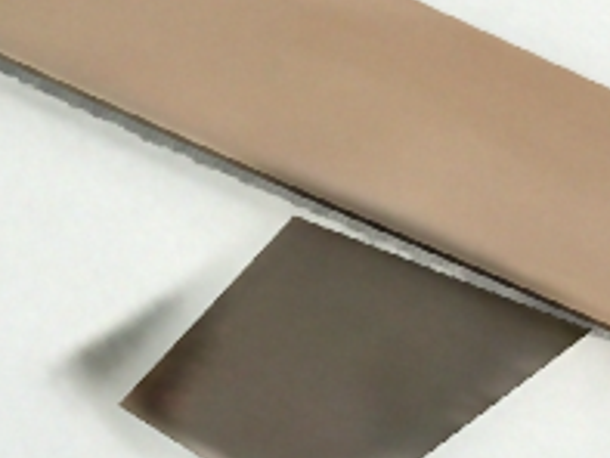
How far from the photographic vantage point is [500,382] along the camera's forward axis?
5.73 inches

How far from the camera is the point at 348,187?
6.38 inches

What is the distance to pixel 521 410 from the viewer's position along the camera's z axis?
0.14m

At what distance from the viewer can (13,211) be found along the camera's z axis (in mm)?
173

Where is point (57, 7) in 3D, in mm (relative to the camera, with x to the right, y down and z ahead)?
(-58, -55, 186)

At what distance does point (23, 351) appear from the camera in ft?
0.52

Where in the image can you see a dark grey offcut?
[236, 388]

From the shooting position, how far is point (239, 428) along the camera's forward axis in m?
0.14

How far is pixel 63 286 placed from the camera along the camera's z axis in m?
0.16

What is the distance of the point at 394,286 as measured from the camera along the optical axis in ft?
0.52
